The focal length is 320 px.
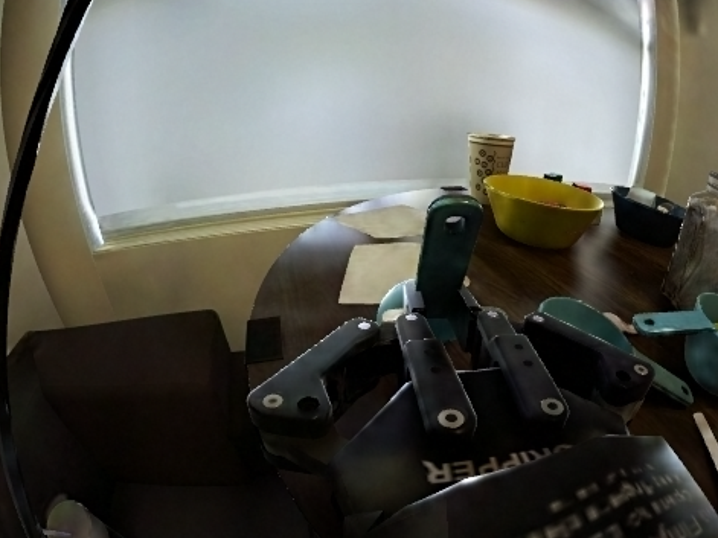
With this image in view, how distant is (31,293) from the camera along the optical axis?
2.501 ft

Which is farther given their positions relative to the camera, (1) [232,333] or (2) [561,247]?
(1) [232,333]

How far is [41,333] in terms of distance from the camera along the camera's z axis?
63.8 cm

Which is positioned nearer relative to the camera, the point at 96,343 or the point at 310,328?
the point at 310,328

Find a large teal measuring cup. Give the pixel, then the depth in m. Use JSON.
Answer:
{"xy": [714, 358], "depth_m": 0.118}

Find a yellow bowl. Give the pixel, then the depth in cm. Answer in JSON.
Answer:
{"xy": [546, 232], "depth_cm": 33.9}

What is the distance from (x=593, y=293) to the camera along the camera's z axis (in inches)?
10.62

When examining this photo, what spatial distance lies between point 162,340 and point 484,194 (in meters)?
0.772

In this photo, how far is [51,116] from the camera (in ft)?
1.998

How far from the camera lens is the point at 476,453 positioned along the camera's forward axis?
0.061 m

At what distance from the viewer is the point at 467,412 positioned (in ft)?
0.219

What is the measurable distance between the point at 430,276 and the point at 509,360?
0.200 feet

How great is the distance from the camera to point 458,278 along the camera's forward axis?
14.0 cm

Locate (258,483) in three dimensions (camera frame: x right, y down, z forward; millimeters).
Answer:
(-283, 597, 726)

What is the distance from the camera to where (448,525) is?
0.030 m

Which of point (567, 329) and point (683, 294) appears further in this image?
point (683, 294)

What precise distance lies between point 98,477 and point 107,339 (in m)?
0.436

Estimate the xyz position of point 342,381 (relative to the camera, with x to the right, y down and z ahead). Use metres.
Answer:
(-0.006, 0.038, 0.103)

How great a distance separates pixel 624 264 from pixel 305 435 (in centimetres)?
44.1
